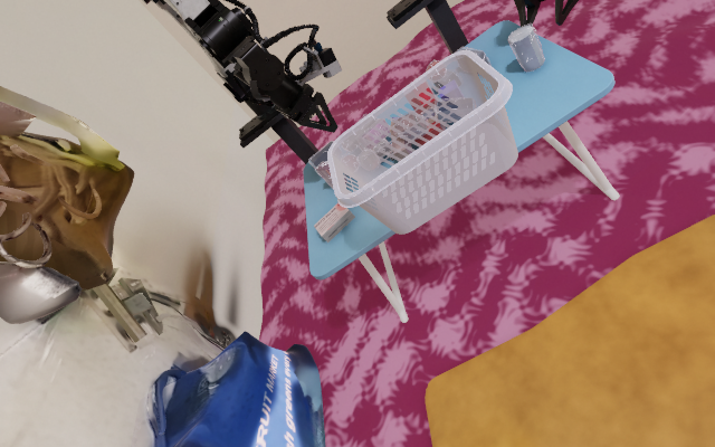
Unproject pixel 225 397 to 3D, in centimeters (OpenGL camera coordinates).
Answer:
(-23.4, -30.7, -79.7)

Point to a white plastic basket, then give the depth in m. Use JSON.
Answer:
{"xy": [445, 176], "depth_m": 0.649}

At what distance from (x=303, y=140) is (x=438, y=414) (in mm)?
722

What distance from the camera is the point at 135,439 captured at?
0.735 m

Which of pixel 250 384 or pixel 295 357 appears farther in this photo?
pixel 295 357

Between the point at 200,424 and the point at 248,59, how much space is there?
1.936ft

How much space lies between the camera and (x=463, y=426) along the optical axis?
709mm

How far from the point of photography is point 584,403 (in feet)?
2.057

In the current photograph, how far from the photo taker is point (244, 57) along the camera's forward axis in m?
0.693

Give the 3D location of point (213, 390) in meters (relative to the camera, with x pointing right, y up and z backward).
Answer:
(-0.258, -0.300, -0.812)

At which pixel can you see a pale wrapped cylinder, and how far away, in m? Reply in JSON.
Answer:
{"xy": [525, 55], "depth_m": 0.767}

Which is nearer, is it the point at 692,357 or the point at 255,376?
the point at 692,357

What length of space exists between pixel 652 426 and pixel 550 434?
126 mm

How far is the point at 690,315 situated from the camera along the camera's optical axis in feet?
2.027

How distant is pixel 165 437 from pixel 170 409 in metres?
0.049

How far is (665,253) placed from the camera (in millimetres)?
692

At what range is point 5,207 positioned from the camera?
0.556 meters

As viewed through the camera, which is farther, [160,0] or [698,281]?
[160,0]

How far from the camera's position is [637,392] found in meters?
0.598
